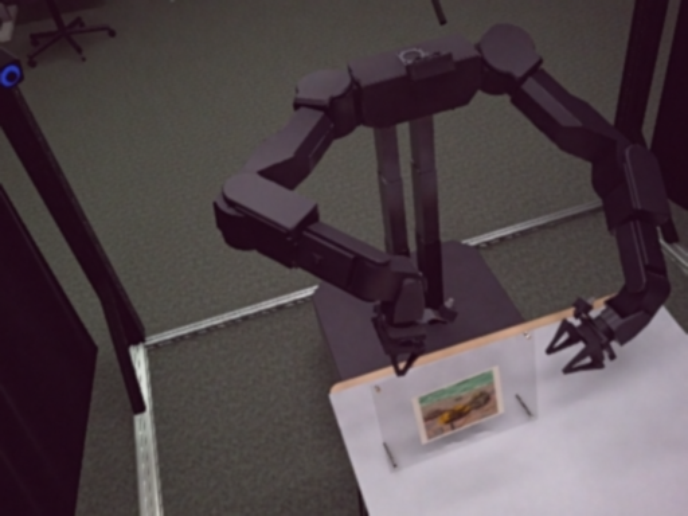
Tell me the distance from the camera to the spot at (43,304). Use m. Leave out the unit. 2.10
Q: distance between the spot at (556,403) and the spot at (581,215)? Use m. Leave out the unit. 1.50
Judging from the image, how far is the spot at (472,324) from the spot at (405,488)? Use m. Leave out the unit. 0.86
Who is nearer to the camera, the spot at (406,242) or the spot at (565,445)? spot at (565,445)
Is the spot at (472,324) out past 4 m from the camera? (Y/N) N.
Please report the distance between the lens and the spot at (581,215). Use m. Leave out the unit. 2.70
